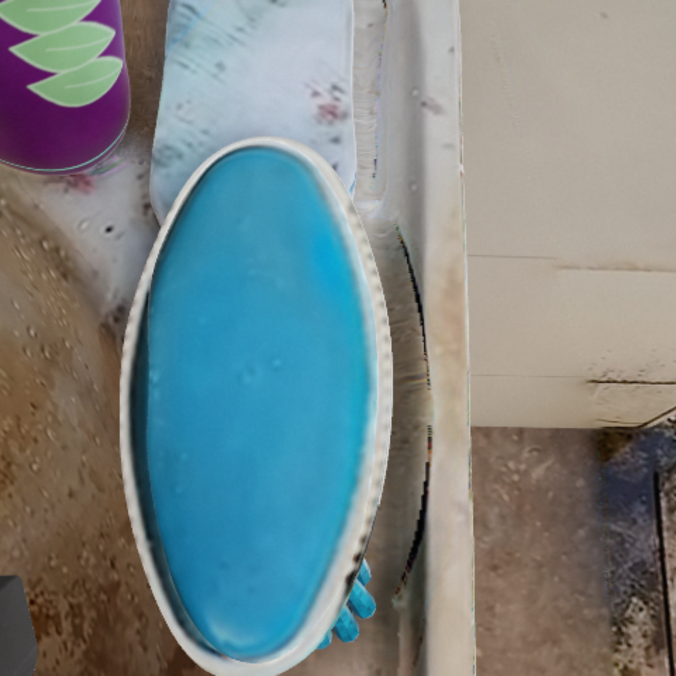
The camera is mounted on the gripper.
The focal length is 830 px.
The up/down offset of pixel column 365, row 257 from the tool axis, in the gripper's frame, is 1.4 cm up.
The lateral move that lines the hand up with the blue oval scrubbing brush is 3.0 cm to the left.
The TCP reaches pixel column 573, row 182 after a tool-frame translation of 12.1 cm to the right, 2.5 cm down and 36.0 cm forward.
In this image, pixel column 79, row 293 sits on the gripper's left.
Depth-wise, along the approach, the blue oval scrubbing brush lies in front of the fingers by 8.1 cm.
